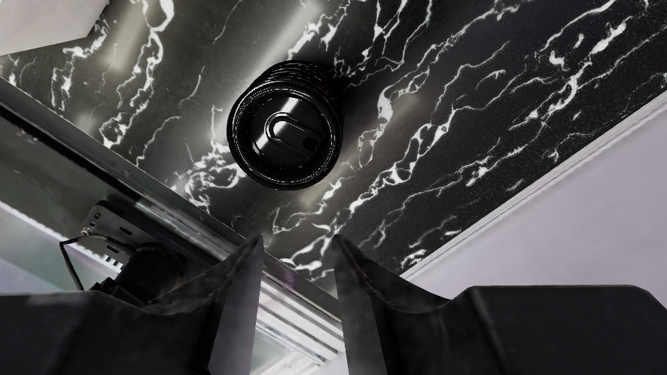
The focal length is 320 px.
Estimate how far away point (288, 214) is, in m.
0.388
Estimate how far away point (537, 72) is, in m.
0.292
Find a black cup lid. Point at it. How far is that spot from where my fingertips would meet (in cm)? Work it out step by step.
Where the fingertips would meet: pixel (297, 230), depth: about 14.4 cm
Black cup lid: pixel (279, 118), depth: about 25.9 cm
Forward = object depth - fingertip depth = 25.9 - 14.4 = 11.5 cm
Right of the fingertips: about -1.8 cm
Down from the fingertips: about -7.1 cm
Total distance = sqrt(forward^2 + right^2 + down^2) = sqrt(11.5^2 + (-1.8)^2 + (-7.1)^2) = 13.6 cm
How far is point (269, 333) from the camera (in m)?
0.500
